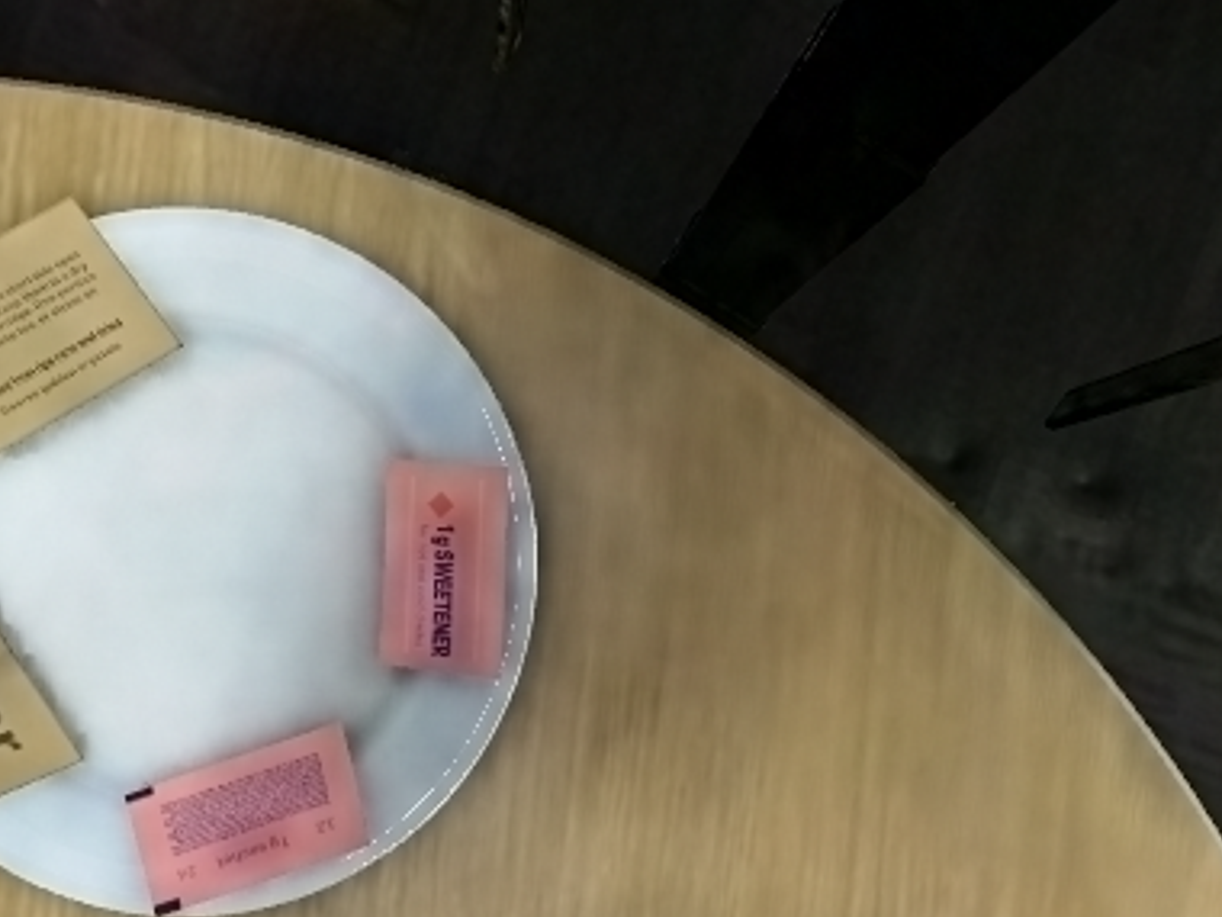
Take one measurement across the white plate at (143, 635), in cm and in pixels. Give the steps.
True size ≈ 15.1 cm
Opposite edges: (9, 646), (504, 415)
Size in pixels = √((504 − 9)² + (646 − 415)²) = 546 px
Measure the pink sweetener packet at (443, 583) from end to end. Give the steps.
True size ≈ 5.6 cm
Opposite edges: (440, 672), (448, 463)
Size in pixels = √((448 − 440)² + (672 − 463)²) = 209 px
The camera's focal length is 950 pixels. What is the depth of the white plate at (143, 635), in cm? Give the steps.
Depth = focal length × true size / size in pixels = 950 × 15.1 / 546 = 26.3 cm
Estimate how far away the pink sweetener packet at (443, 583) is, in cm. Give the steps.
Depth = focal length × true size / size in pixels = 950 × 5.6 / 209 = 25.5 cm
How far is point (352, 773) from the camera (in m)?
0.26
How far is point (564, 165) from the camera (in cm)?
97.7
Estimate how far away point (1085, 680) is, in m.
0.27
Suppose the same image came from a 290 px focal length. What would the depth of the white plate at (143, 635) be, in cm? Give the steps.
Depth = focal length × true size / size in pixels = 290 × 15.1 / 546 = 8.0 cm
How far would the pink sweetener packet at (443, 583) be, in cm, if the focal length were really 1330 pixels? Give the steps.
Depth = focal length × true size / size in pixels = 1330 × 5.6 / 209 = 35.6 cm
